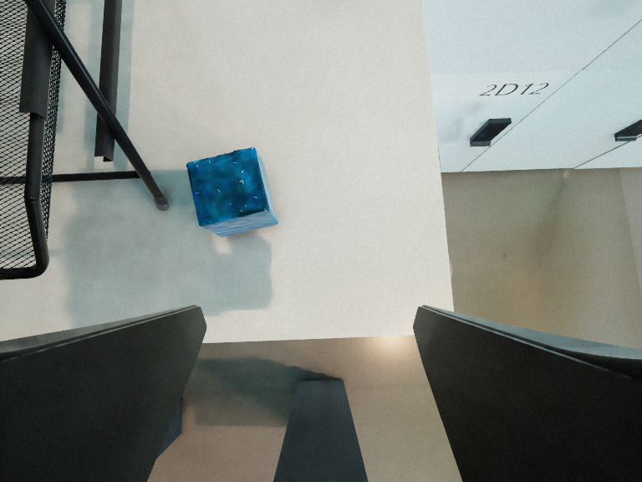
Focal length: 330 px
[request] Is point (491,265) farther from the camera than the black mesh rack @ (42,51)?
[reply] Yes
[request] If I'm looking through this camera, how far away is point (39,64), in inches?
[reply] Around 7.4 in
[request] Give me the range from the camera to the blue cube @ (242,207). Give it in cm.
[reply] Around 26.3 cm
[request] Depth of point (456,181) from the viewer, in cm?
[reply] Around 111.8 cm
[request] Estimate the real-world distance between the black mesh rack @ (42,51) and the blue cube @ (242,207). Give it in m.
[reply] Around 0.148 m
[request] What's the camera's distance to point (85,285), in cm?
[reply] Around 31.4 cm
